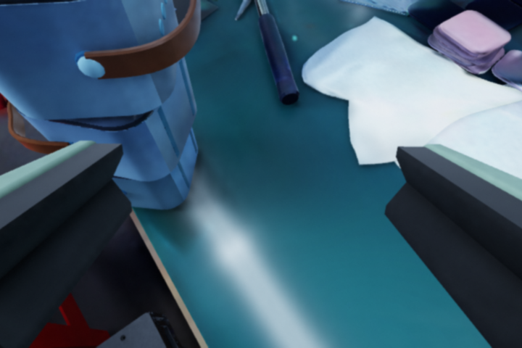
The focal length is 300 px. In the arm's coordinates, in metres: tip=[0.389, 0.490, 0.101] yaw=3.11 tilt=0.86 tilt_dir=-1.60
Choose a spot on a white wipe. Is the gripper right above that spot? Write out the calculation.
White wipe: pixel (368, 60)
Going straight down, the gripper lands at: (254, 266)
Error right in the picture ≈ 0.136 m
Error up in the picture ≈ 0.244 m
Picture right, in the arm's axes = (cos(yaw), sin(yaw)) = (cos(3.11), sin(3.11)) = (-1.000, 0.032)
Picture up, in the arm's axes = (-sin(yaw), cos(yaw)) = (-0.032, -1.000)
Move = error right × picture right + error up × picture up = 0.136 × (-1.000, 0.032) + 0.244 × (-0.032, -1.000) = (-0.144, -0.240) m
New position = tip + move = (0.389, 0.490) + (-0.144, -0.240) = (0.245, 0.250) m
Distance to move = √((-0.144)² + (-0.240)²) = 0.280 m
Lined up (within 0.02 m)? 0.280 ≥ 0.02, so no
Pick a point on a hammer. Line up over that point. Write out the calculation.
Hammer: pixel (266, 20)
Going straight down, the gripper lands at: (254, 266)
Error right in the picture ≈ 0.012 m
Error up in the picture ≈ 0.291 m
Picture right, in the arm's axes = (cos(yaw), sin(yaw)) = (cos(3.11), sin(3.11)) = (-1.000, 0.032)
Picture up, in the arm's axes = (-sin(yaw), cos(yaw)) = (-0.032, -1.000)
Move = error right × picture right + error up × picture up = 0.012 × (-1.000, 0.032) + 0.291 × (-0.032, -1.000) = (-0.021, -0.291) m
New position = tip + move = (0.389, 0.490) + (-0.021, -0.291) = (0.368, 0.199) m
Distance to move = √((-0.021)² + (-0.291)²) = 0.292 m
Lined up before moving (within 0.02 m)? 0.292 ≥ 0.02, so no
